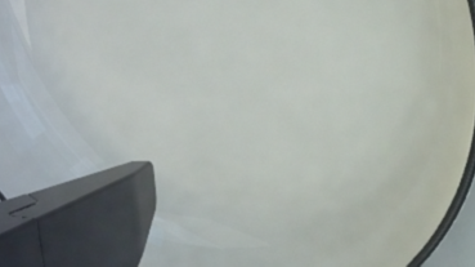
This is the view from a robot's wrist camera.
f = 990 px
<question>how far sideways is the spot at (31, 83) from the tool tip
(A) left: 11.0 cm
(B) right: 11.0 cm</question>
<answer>A</answer>
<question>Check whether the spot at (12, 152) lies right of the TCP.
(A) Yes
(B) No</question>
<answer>B</answer>
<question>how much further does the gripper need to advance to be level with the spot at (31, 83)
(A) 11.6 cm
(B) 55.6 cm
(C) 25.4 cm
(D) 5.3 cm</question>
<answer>A</answer>
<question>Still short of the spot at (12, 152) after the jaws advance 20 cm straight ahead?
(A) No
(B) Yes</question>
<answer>A</answer>
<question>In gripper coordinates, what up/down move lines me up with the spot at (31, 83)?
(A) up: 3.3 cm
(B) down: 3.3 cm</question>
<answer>B</answer>
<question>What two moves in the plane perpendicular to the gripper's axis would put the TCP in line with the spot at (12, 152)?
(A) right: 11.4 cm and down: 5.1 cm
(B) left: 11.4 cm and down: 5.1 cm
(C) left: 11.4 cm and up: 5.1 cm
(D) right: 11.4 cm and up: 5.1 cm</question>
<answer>B</answer>
